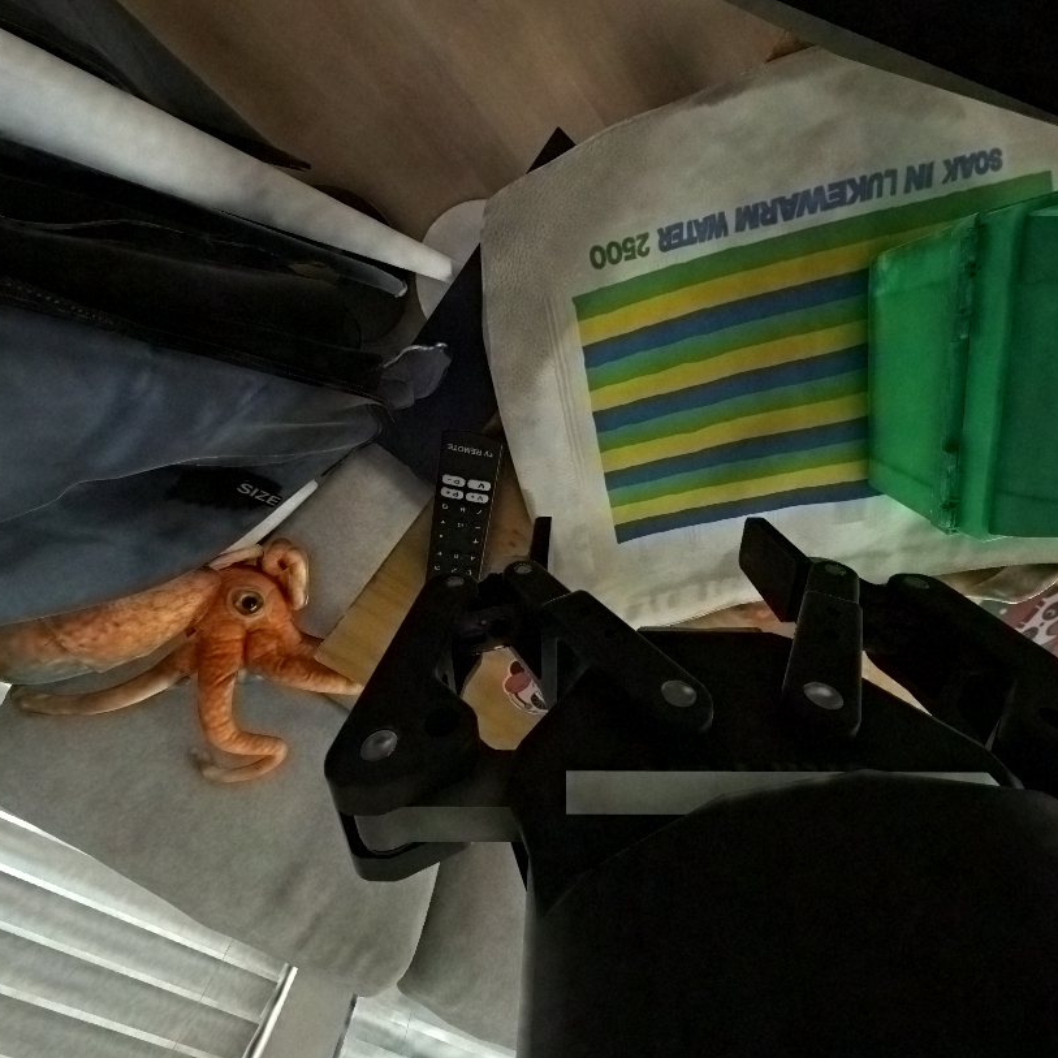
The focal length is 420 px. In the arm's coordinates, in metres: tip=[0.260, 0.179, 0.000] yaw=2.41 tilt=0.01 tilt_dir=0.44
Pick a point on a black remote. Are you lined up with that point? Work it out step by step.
Black remote: pixel (478, 482)
Going straight down, the gripper lands at: (617, 460)
Offset right in the picture ≈ -0.087 m
Offset up in the picture ≈ -0.011 m
Picture right, in the arm's axes = (cos(yaw), sin(yaw)) = (cos(2.41), sin(2.41)) = (-0.744, 0.668)
Picture up, in the arm's axes = (-sin(yaw), cos(yaw)) = (-0.668, -0.744)
Move = offset right × picture right + offset up × picture up = -0.087 × (-0.744, 0.668) + (-0.011) × (-0.668, -0.744) = (0.072, -0.050) m
Goal = tip + move = (0.260, 0.179) + (0.072, -0.050) = (0.332, 0.129) m
Distance to move = √(0.072² + (-0.050)²) = 0.088 m
Lined up (within 0.02 m)? 0.088 ≥ 0.02, so no
